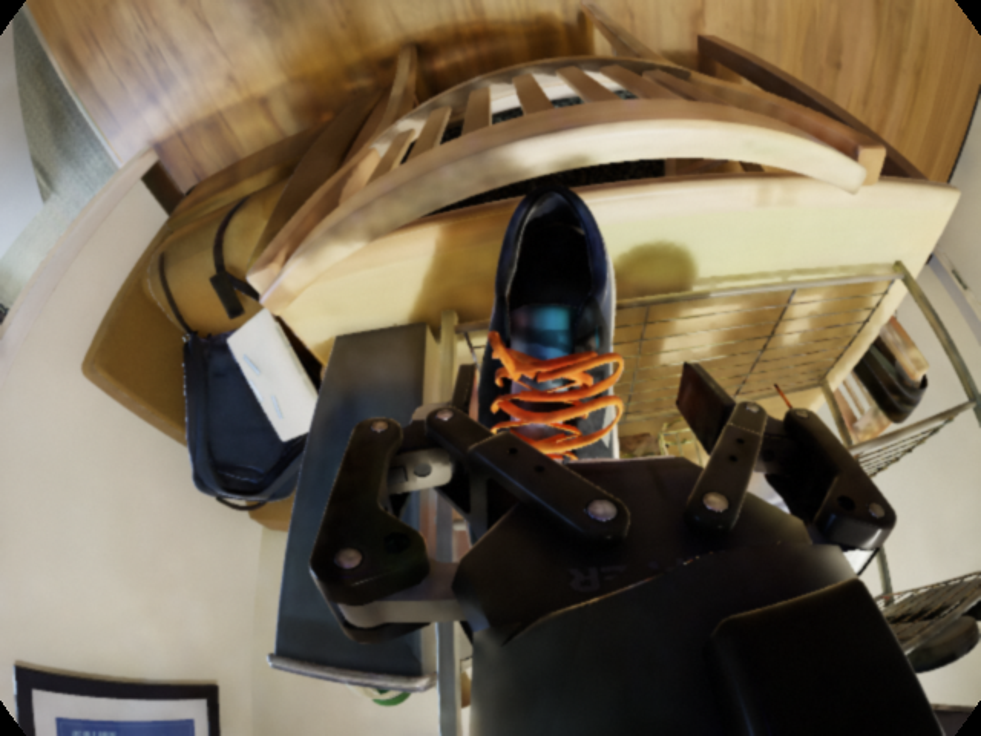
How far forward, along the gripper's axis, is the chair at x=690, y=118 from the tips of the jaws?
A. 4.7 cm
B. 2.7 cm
A
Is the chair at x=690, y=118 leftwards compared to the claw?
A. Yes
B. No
B
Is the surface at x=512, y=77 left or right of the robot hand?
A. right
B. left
B
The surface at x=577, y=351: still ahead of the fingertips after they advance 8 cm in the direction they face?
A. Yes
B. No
B
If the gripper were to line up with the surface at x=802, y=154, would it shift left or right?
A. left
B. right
B
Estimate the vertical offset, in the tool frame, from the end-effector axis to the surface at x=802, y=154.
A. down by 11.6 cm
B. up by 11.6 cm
B
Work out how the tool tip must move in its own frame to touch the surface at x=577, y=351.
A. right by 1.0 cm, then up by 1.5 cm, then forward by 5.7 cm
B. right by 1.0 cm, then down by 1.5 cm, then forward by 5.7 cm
B
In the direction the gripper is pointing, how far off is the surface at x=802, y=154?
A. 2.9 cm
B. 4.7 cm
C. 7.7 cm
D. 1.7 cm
B
